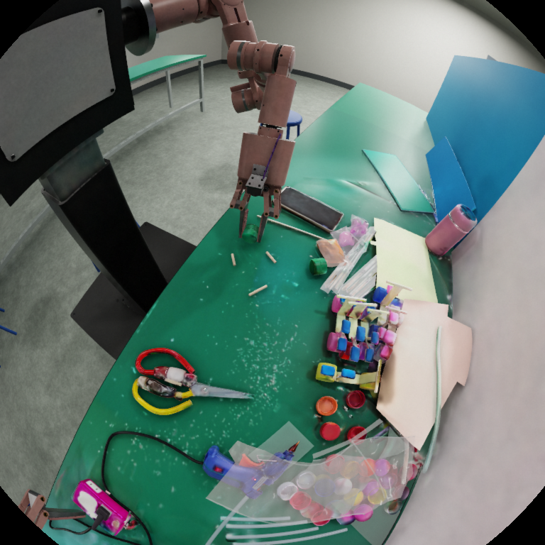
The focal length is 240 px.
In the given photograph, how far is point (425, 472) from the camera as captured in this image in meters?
0.25

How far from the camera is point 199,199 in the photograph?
61.77 inches

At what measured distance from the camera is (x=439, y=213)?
62.2 cm

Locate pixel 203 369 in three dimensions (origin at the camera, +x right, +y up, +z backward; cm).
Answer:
(-11.3, -15.8, -35.6)

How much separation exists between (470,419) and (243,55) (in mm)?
697

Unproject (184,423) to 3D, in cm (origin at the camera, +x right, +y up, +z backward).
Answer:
(-13.8, -23.8, -30.7)

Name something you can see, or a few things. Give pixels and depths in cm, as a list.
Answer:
- black phone (316, 216): 53.8 cm
- pink bottle (439, 238): 50.6 cm
- pale pink paper sheet (414, 395): 33.4 cm
- black cord (125, 432): 27.5 cm
- scissors (177, 377): 32.7 cm
- green board (392, 169): 71.6 cm

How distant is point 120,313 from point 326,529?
917 mm

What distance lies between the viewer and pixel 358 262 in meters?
0.50

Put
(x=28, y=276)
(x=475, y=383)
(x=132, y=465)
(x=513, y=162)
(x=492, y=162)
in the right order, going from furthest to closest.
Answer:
1. (x=28, y=276)
2. (x=492, y=162)
3. (x=513, y=162)
4. (x=475, y=383)
5. (x=132, y=465)

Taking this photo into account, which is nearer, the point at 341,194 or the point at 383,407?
the point at 383,407

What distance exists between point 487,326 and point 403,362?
190 mm

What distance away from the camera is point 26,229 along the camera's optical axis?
1076 millimetres

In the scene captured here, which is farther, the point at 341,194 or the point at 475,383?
the point at 341,194

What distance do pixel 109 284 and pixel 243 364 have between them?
79.3 cm

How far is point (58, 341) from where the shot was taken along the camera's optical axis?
0.95 m

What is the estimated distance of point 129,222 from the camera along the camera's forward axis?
19.81 inches

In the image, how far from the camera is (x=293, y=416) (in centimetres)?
33.2
